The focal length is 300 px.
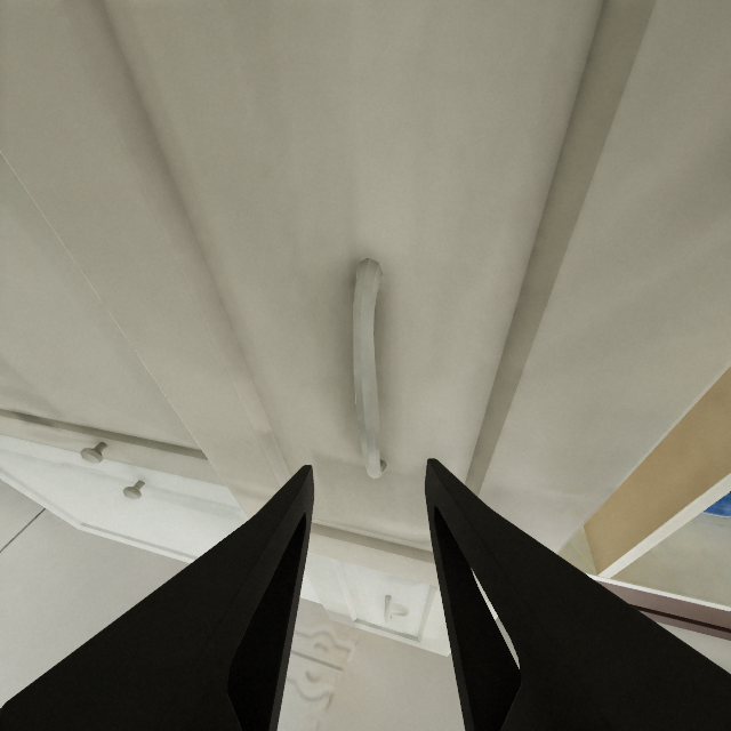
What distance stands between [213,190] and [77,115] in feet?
0.116

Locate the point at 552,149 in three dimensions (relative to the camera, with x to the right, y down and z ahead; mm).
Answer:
(39, -45, 63)

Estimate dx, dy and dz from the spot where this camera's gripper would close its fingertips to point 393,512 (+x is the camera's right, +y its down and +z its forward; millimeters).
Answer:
(15, 45, 67)

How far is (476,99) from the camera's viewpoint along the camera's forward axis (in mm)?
59

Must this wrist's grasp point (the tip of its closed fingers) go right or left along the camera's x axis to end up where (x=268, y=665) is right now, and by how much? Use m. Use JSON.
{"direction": "left", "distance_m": 0.024}

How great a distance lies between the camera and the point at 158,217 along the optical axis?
3.55 inches

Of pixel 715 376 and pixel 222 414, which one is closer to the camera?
pixel 715 376

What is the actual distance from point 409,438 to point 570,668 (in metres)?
0.093

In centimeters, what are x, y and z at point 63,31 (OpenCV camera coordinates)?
(-6.6, -7.3, 6.6)

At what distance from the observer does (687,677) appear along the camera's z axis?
0.034 m

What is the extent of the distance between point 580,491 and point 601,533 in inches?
24.61

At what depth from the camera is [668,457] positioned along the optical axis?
0.429 metres

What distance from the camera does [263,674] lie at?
0.071 metres

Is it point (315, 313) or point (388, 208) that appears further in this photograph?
point (315, 313)

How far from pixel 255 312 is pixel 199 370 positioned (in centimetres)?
4.7

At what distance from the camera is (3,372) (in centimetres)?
26.5

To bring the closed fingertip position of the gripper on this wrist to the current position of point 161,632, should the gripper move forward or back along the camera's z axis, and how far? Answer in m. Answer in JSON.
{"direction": "back", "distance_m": 0.065}

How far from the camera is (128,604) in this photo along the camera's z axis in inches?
37.72

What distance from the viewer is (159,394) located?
23.1 cm

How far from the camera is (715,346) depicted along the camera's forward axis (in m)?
0.075

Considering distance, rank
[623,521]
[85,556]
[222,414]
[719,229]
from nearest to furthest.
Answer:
[719,229] < [222,414] < [623,521] < [85,556]

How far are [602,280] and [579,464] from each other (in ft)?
0.240

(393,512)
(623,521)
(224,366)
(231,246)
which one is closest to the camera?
(231,246)

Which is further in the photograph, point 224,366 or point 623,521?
point 623,521

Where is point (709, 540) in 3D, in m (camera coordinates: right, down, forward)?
(0.676, 0.344, 0.597)

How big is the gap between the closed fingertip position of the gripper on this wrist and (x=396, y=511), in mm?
80

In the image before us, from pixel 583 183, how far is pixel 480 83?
28mm
